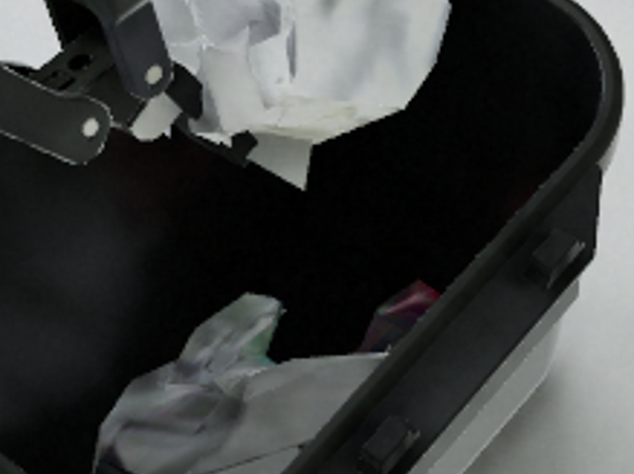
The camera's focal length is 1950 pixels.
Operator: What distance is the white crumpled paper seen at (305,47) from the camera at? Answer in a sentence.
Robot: The white crumpled paper seen at (305,47) is at a depth of 429 millimetres.
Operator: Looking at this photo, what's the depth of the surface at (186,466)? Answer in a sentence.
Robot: From the viewpoint of this photo, the surface at (186,466) is 529 millimetres away.
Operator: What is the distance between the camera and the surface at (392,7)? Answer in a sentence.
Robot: The surface at (392,7) appears at a camera distance of 439 millimetres.
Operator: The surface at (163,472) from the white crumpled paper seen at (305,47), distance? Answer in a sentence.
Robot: The vector from the surface at (163,472) to the white crumpled paper seen at (305,47) has a length of 149 millimetres.
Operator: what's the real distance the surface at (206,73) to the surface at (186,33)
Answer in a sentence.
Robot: The distance from the surface at (206,73) to the surface at (186,33) is 64 millimetres.
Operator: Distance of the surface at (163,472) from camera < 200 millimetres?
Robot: No.
